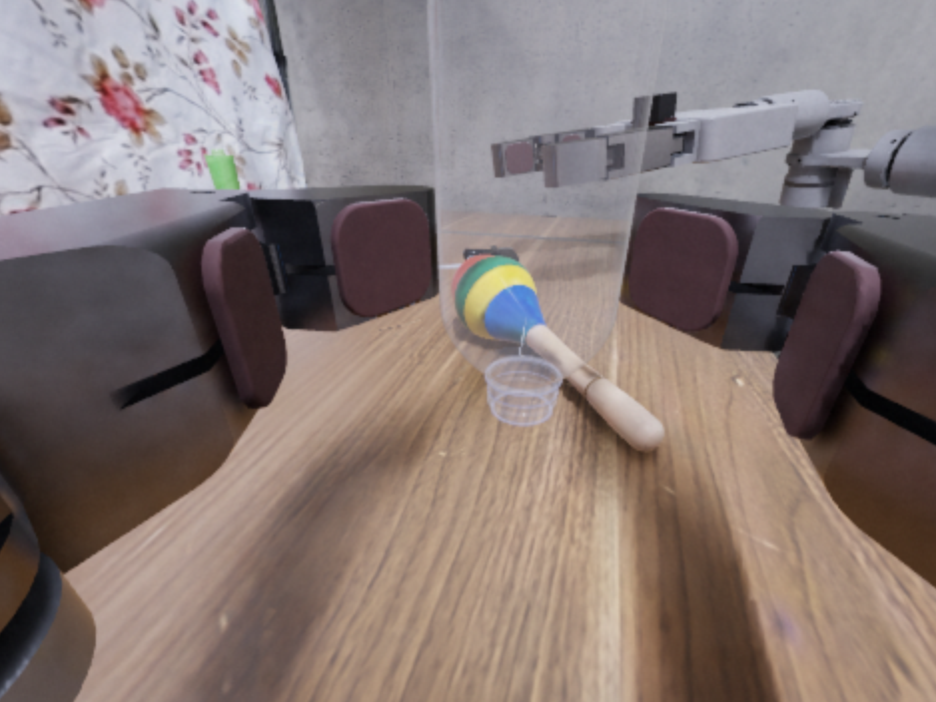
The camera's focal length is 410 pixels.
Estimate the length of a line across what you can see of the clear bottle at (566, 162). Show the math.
Physical span ≈ 5.5 cm
Edges: (433, 141), (640, 175)
Span in pixels = √((640 − 433)² + (175 − 141)²) = 210 px
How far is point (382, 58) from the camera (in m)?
0.79
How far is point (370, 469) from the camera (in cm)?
18.0
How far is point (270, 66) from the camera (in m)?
0.74
